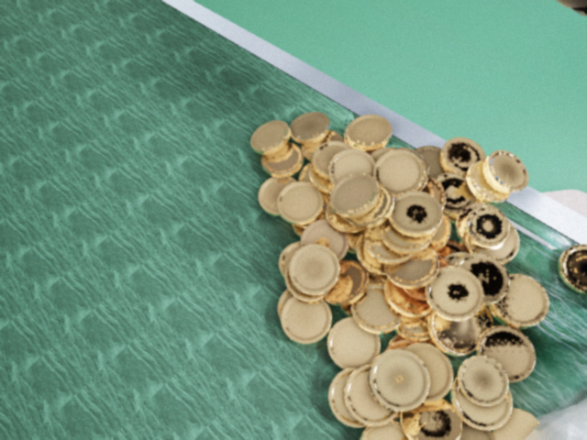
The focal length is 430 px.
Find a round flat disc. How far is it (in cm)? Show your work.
Position in the image: (486, 382)
Opposite edges: (457, 380), (509, 380)
Size in pixels = 509 - 457 = 52 px
True size: about 6.2 cm
Distance from the camera = focal length * true size / size in pixels = 430 * 6.2 / 52 = 51.3 cm
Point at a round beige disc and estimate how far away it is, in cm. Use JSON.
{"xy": [376, 322], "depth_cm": 59.6}
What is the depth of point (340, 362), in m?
0.600
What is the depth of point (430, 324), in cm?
58.1
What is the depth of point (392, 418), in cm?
54.4
